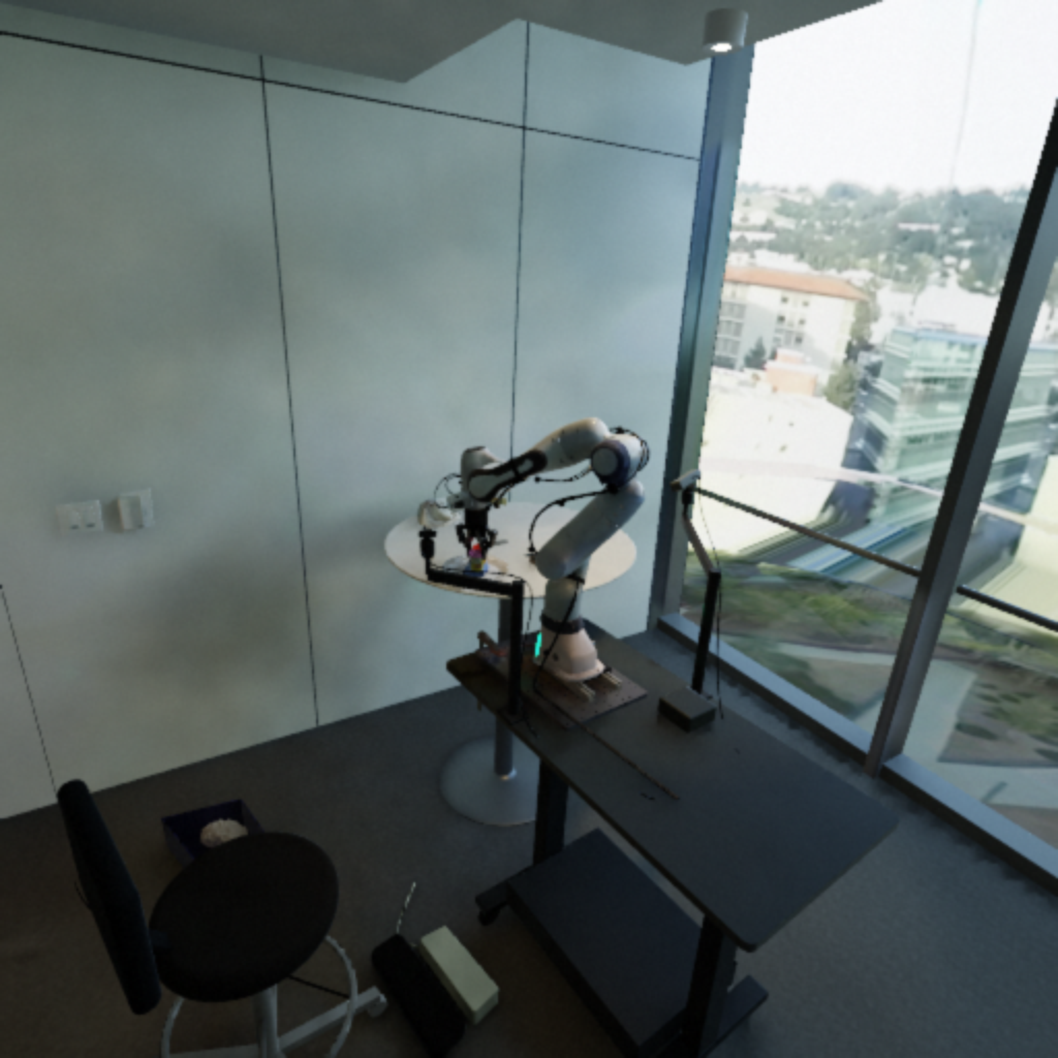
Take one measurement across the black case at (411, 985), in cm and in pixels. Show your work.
Real size ~ 36.5 cm
Edges: (383, 942), (453, 1047)
Size in pixels = sqrt((453 - 383)**2 + (1047 - 942)**2) = 126 px
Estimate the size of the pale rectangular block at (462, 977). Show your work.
Real size ~ 28.5 cm
Edges: (428, 934), (489, 1011)
Size in pixels = sqrt((489 - 428)**2 + (1011 - 934)**2) = 98 px
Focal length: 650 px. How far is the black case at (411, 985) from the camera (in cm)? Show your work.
Distance from the camera = focal length * real size / size in pixels = 650 * 36.5 / 126 = 188.3 cm
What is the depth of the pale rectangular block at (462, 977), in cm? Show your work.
Distance from the camera = focal length * real size / size in pixels = 650 * 28.5 / 98 = 189.0 cm
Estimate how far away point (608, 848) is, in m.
2.229
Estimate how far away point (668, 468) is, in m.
3.662
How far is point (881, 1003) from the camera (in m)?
1.978
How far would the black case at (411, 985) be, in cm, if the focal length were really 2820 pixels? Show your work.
Distance from the camera = focal length * real size / size in pixels = 2820 * 36.5 / 126 = 816.9 cm
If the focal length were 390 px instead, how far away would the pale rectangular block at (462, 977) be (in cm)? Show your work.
Distance from the camera = focal length * real size / size in pixels = 390 * 28.5 / 98 = 113.4 cm
